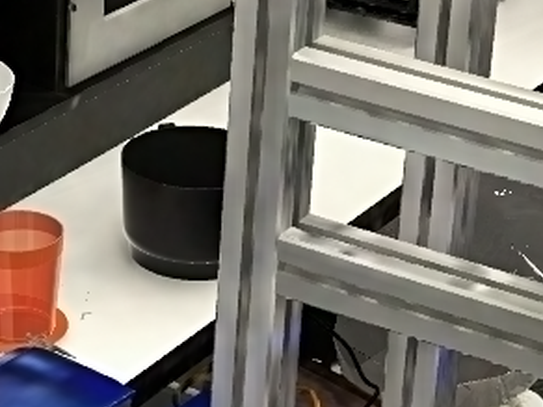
Operator: depth from camera for the orange-red cup at pixel (32,246)
No need to be exact.
Robot: ~2.2 m.
Operator: Quick one: depth of the point at (121,119)? No need to be exact.
Robot: ~2.5 m.
Operator: Determine whether the point at (105,259) is positioned at a distance of less than 1 m from the camera. Answer yes or no.
Robot: No.
Operator: What's the depth to the point at (82,318)? No need to be exact.
Robot: ~2.3 m.
Operator: What's the depth to the point at (153,186)? No need to be exact.
Robot: ~2.3 m.
Operator: How far does the point at (110,39) lie from the point of view of this shot? No need to be exact.
Robot: ~2.5 m.
